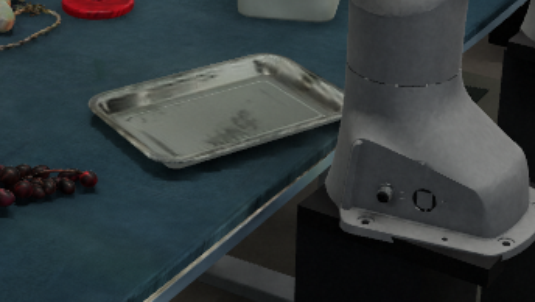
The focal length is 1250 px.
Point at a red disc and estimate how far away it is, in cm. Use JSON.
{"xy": [122, 3], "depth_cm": 167.6}
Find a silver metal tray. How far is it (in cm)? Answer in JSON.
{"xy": [190, 112], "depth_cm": 140.9}
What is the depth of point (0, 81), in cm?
146.4
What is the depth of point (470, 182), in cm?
114.3
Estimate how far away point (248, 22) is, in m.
1.673
